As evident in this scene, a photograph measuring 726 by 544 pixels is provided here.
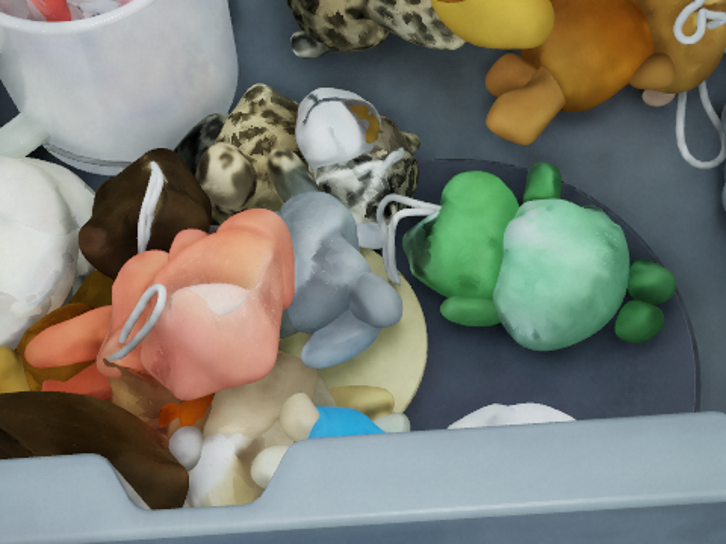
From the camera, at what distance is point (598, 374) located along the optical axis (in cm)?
48.1

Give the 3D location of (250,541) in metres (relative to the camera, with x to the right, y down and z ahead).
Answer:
(-0.021, 0.051, 0.311)

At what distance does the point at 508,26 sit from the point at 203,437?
0.160 metres

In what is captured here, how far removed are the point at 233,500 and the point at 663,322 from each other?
135mm

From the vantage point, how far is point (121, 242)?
46.8cm

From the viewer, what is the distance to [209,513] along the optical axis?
0.307m

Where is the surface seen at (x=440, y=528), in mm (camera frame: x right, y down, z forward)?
(15, 48, 309)

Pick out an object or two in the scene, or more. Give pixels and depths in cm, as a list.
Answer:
- coral plush toy [220, 321]: 42.2 cm
- green plush turtle [561, 302]: 46.6 cm

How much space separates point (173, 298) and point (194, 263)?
13 millimetres

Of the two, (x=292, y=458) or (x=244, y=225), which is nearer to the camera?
(x=292, y=458)

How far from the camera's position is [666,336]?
0.484 meters

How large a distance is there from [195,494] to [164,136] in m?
0.118

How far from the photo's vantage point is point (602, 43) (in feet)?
1.594

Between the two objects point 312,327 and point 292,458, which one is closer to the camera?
point 292,458

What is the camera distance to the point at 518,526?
0.310m

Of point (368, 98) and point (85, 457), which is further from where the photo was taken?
point (368, 98)

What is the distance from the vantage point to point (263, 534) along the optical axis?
1.010ft

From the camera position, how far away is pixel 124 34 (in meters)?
0.448
